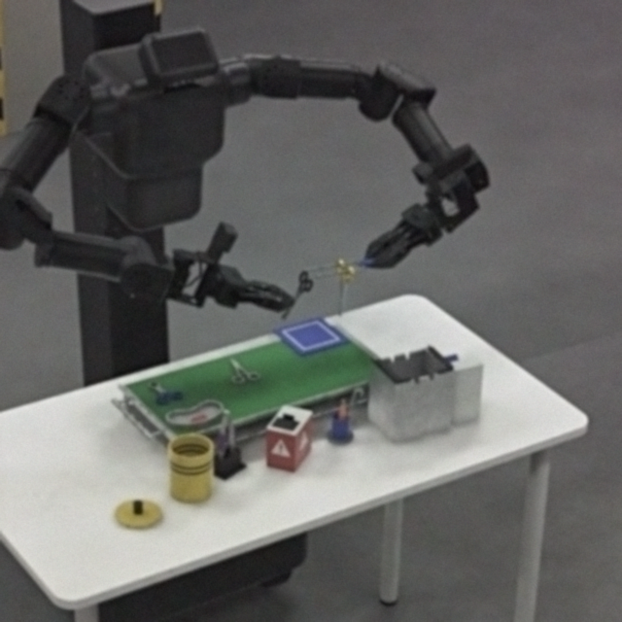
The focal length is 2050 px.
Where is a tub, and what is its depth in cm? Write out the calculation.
Pixel: (195, 479)
Opposite edges: (190, 434), (190, 504)
Apparent size = 504 - 434 = 70 px
True size ≈ 13.3 cm
Depth = focal length × true size / apparent size = 2050 × 13.3 / 70 = 389.5 cm
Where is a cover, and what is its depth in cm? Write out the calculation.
Pixel: (141, 509)
Opposite edges: (114, 513), (161, 513)
Apparent size = 161 - 114 = 47 px
True size ≈ 8.7 cm
Depth = focal length × true size / apparent size = 2050 × 8.7 / 47 = 379.5 cm
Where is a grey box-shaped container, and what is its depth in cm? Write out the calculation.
Pixel: (430, 405)
Opposite edges: (368, 404), (482, 376)
Apparent size = √((482 - 368)² + (404 - 376)²) = 117 px
True size ≈ 23.7 cm
Depth = focal length × true size / apparent size = 2050 × 23.7 / 117 = 415.3 cm
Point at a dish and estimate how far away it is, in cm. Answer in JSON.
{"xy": [179, 422], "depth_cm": 400.4}
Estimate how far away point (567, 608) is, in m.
4.940
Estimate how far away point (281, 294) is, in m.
4.183
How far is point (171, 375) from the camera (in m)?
4.164
